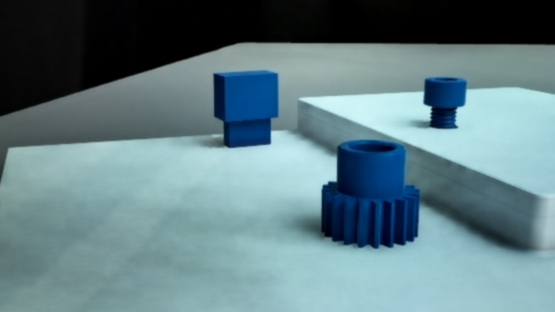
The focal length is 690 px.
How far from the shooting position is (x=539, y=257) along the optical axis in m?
0.147

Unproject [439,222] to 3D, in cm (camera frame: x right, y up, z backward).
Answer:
(4.0, -1.6, -17.0)

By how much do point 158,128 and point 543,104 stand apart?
169mm

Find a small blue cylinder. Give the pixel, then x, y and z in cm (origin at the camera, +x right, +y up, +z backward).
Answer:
[445,100], at (5.1, 1.7, -21.2)

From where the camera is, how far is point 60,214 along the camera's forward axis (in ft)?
0.577

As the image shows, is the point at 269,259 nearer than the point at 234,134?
Yes

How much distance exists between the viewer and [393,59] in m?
0.679

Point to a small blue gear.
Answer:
(366, 215)

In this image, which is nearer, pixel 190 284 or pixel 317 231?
pixel 190 284

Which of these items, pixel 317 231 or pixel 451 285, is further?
pixel 317 231

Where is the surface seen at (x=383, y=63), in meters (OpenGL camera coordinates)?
(0.096, 0.084, -0.632)

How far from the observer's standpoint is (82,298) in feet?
0.417

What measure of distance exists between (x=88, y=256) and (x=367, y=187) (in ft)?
0.204

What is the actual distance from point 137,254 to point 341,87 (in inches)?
13.18

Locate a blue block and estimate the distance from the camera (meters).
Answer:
(246,107), 0.250 meters

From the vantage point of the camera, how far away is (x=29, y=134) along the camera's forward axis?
0.310 metres

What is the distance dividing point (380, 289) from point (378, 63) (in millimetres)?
518

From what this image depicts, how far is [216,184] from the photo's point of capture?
0.669ft

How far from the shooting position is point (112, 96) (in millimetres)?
430

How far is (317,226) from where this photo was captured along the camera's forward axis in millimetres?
167
